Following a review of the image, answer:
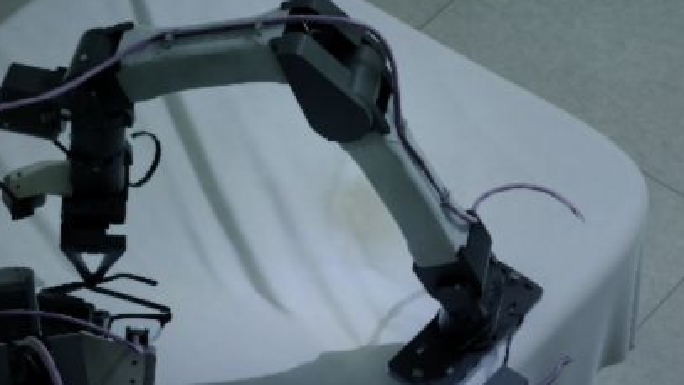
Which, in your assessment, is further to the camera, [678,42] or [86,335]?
[678,42]

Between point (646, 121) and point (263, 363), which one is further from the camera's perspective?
point (646, 121)

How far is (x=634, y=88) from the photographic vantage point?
11.118 feet

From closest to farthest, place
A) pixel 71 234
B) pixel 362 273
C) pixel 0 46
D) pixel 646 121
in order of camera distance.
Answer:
pixel 71 234 → pixel 362 273 → pixel 0 46 → pixel 646 121

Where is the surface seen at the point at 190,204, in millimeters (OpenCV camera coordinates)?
(-172, 13, 2474)

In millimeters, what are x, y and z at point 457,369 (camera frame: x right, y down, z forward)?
(123, 187, 2296)

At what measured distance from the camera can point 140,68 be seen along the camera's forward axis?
209.7 cm

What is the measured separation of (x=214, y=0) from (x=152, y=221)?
350 millimetres

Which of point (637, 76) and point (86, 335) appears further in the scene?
point (637, 76)

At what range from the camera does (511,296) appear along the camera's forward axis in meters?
2.37

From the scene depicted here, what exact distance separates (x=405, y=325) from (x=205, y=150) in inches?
12.96

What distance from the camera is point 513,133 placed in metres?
2.57

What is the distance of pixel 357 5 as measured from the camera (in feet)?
8.84

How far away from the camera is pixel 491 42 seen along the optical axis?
135.29 inches

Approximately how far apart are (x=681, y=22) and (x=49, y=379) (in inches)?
75.61

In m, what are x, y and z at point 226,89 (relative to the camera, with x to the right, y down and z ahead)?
(-0.138, -0.122, 2.588)

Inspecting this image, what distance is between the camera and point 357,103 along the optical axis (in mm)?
2048

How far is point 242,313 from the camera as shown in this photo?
2.39 metres

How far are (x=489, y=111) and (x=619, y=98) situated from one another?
0.83 meters

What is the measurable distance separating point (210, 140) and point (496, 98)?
0.35 metres

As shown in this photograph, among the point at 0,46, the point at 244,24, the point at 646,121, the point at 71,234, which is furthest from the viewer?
the point at 646,121

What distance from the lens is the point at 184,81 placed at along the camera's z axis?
210.6cm

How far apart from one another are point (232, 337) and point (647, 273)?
95.7 centimetres
